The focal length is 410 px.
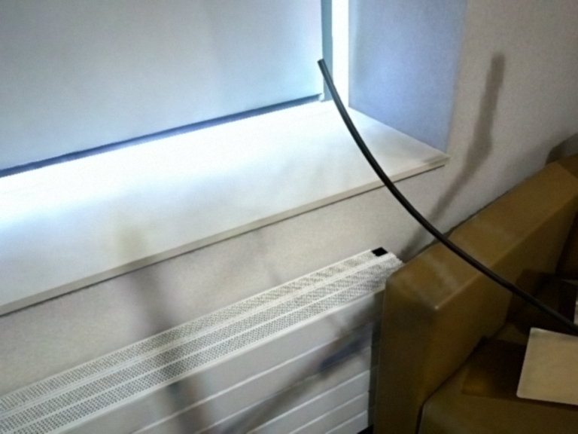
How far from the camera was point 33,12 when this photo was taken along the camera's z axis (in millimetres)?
745

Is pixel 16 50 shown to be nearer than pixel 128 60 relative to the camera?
Yes

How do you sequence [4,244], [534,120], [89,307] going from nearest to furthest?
1. [89,307]
2. [4,244]
3. [534,120]

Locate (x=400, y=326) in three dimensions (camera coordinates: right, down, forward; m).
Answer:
(0.193, 0.189, 0.713)

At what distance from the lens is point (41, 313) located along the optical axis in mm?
624

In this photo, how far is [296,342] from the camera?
72.8 cm

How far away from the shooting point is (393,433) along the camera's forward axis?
883 millimetres

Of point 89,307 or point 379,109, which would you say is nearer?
point 89,307

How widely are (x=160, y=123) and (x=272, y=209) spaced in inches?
15.57

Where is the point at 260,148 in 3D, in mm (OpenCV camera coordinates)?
(-65, -156, 946)

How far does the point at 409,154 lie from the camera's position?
34.02 inches

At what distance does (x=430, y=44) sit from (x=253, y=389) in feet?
2.404

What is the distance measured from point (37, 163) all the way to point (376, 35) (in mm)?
789

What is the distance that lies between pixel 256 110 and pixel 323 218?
0.385 m

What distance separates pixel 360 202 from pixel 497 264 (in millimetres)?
266

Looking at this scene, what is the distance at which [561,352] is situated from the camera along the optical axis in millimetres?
641

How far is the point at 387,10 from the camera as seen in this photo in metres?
0.884

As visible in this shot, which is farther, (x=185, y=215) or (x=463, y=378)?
(x=463, y=378)

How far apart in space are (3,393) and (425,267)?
72.0cm

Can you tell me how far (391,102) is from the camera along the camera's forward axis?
38.08 inches

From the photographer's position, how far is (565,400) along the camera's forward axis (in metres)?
0.576

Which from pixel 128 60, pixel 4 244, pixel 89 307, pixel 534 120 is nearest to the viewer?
pixel 89 307

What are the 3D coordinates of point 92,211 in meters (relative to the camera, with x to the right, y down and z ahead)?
(-0.367, -0.011, 0.769)
